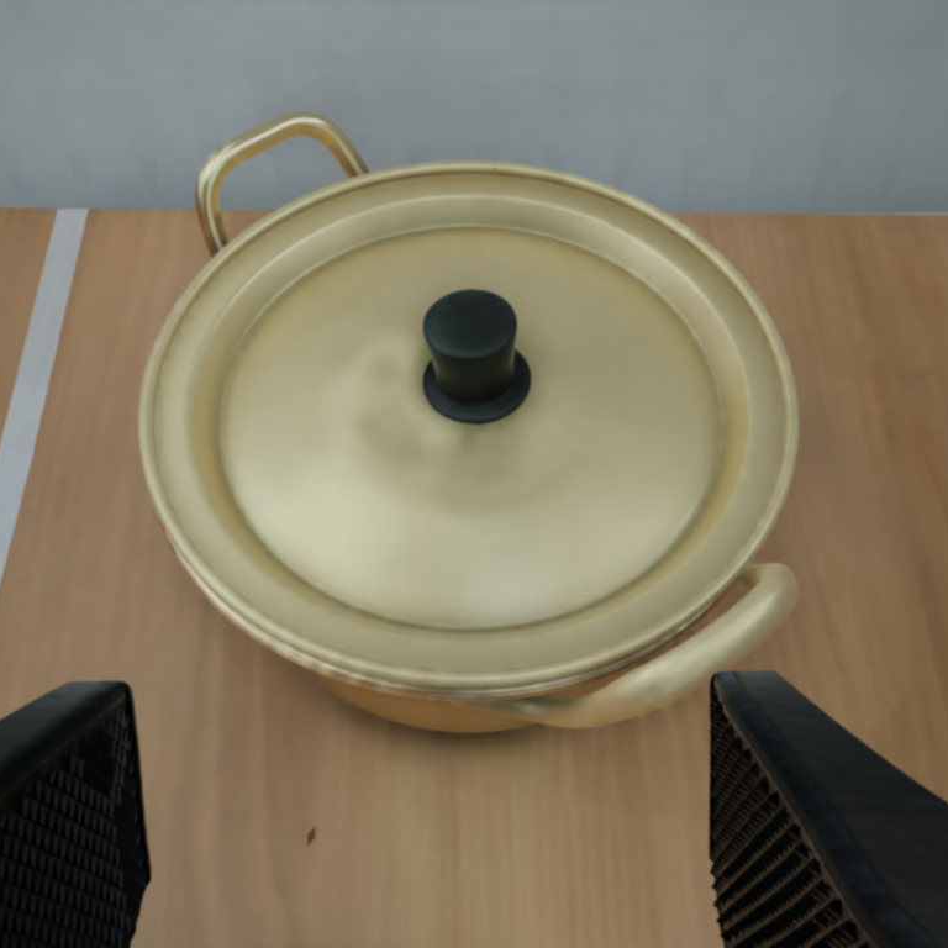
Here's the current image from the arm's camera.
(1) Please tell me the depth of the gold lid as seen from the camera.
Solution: Looks like 29.7 centimeters.
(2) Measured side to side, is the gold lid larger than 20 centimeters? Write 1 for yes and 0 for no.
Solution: 0
